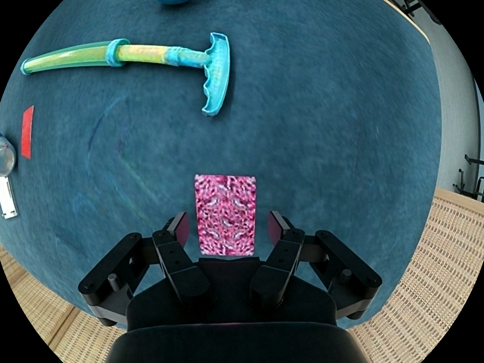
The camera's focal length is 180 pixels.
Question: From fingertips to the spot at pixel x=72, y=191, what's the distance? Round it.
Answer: About 21 cm from the spot at pixel x=72, y=191.

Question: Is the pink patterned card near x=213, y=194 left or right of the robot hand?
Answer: Left, as far as I can tell.

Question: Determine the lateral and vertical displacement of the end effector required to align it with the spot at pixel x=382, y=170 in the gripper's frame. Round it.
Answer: Approximately 20 cm right and 4 cm up.

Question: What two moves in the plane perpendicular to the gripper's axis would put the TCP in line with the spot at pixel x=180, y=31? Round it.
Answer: You'd move 5 cm left and 19 cm up.

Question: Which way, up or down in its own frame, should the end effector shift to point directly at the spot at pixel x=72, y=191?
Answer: Go up.

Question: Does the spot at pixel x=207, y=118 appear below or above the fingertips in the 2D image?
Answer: The spot at pixel x=207, y=118 appears above the fingertips in the 2D image.

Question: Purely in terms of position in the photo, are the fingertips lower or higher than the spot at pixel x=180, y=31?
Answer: In the photo, the fingertips appear lower than the spot at pixel x=180, y=31.

